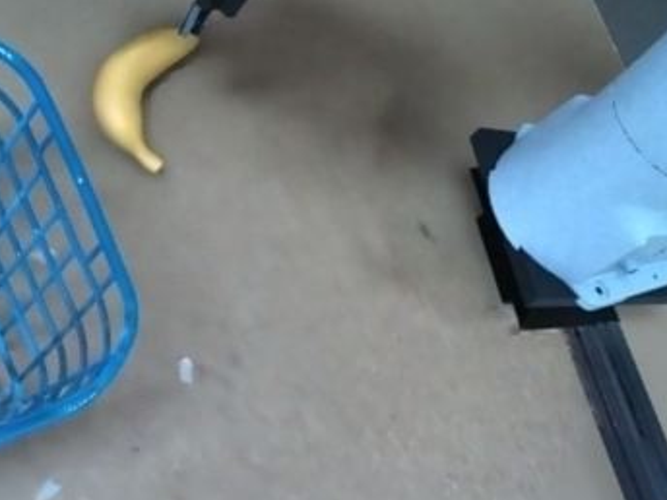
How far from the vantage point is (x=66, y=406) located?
394mm

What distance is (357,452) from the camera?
2.136 ft

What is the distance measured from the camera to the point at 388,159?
0.815 meters

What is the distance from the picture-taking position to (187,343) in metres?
0.627

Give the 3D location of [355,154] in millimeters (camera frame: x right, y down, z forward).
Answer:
(23, -97, 798)

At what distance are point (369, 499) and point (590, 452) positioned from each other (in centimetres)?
24.0

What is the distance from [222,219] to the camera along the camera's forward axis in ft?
2.270

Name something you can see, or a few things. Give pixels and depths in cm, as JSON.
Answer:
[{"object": "banana", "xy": [154, 49], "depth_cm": 70.0}]

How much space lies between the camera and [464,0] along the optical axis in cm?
100.6

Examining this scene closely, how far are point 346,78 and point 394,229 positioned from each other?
0.594 ft

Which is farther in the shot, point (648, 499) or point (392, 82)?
point (392, 82)

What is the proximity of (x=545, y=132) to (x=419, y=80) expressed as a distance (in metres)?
0.244

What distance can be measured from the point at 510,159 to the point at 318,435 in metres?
0.286

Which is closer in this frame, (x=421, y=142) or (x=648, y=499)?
(x=648, y=499)

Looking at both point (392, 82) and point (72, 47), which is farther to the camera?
point (392, 82)

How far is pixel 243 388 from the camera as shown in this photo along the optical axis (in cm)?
63.2

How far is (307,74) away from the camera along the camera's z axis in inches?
32.23

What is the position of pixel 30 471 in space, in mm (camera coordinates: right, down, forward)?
(-196, 142, 539)
